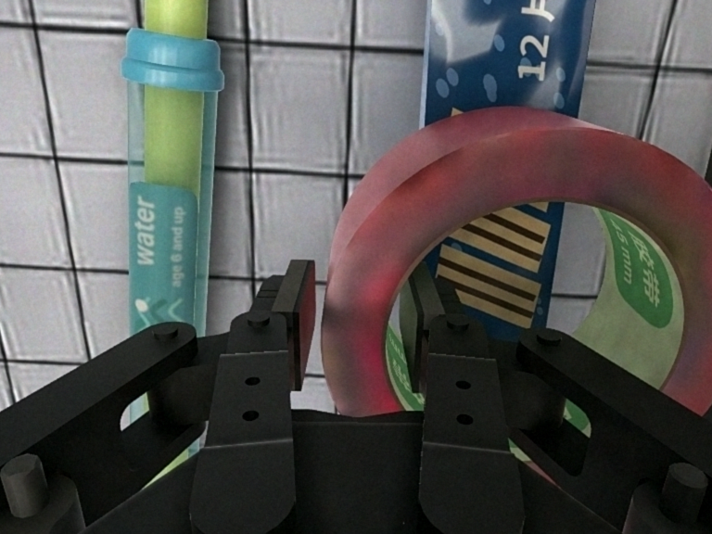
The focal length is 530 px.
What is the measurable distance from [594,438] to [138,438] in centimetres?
8.9

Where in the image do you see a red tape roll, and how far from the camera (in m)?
[696,294], 0.129 m

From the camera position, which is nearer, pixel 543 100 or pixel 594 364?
pixel 594 364

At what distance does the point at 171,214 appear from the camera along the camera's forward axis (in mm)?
194

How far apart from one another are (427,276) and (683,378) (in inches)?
2.82

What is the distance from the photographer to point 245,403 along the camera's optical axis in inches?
3.23

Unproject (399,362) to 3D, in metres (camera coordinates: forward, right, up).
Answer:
(0.164, 0.013, -0.029)

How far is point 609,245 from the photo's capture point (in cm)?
16.9

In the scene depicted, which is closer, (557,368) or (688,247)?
(557,368)

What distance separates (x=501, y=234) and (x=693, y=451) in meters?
0.098

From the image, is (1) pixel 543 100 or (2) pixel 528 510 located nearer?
(2) pixel 528 510

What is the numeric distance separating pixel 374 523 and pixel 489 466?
0.055 ft

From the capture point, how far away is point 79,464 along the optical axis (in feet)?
0.291

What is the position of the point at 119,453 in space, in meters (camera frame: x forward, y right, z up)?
(0.097, -0.043, -0.034)

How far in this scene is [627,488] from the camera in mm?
90

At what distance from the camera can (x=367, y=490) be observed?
74 millimetres

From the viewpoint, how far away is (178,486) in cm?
7.4

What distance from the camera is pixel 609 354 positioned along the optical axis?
6.43 inches
